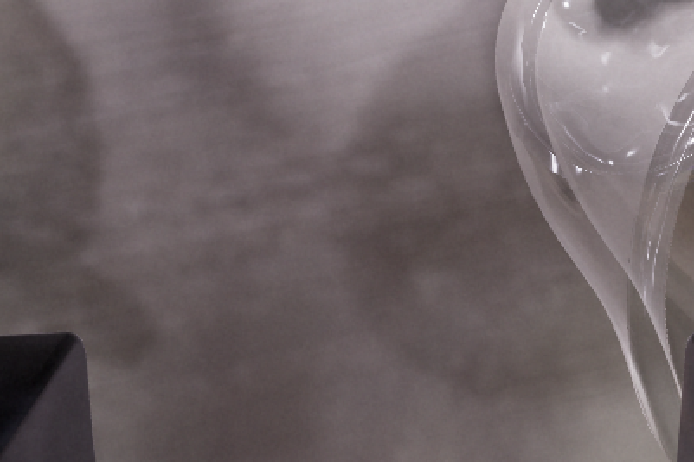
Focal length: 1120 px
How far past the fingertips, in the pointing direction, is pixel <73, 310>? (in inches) 5 inches
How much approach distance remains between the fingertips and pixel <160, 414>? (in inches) 6 inches
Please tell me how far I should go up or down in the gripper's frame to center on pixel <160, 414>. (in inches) 3 inches down
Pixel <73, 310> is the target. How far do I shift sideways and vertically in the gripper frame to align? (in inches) 3 inches left; 2 inches down
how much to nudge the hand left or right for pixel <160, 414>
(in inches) 2 inches left
